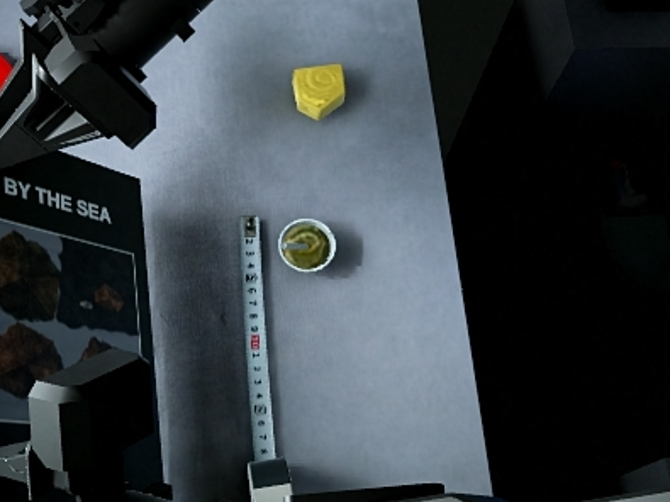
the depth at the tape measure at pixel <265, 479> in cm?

61.2

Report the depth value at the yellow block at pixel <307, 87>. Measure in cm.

76.5

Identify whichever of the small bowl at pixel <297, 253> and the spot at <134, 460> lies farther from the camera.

small bowl at pixel <297, 253>

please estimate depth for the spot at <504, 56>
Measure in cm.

103.2

